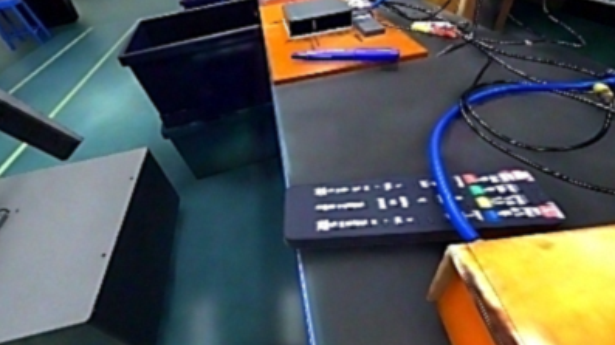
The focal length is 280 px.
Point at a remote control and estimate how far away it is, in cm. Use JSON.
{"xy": [378, 212], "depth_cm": 18.9}
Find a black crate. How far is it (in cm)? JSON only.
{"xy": [186, 67], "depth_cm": 93.0}
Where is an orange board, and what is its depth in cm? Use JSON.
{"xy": [383, 36], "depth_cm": 43.1}
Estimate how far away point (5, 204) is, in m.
0.81
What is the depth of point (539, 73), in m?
0.32
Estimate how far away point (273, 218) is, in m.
1.05
